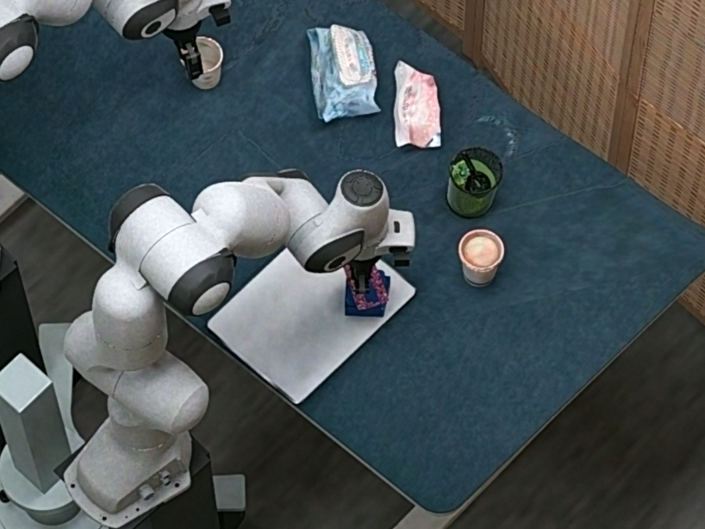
1. Could you estimate how far the green pen holder at 471,208 is from the camera?
Around 4.60 meters.
2. What distance separates point 197,494 from the camera?
Around 4.56 meters.
3. Tell me how far into the scene the white paper cup at 483,276 sits, measured from the camera.
Around 4.53 meters.
4. Where along the depth axis is the light blue wet wipes pack at 336,54, counting from the camera?
Around 4.71 meters.
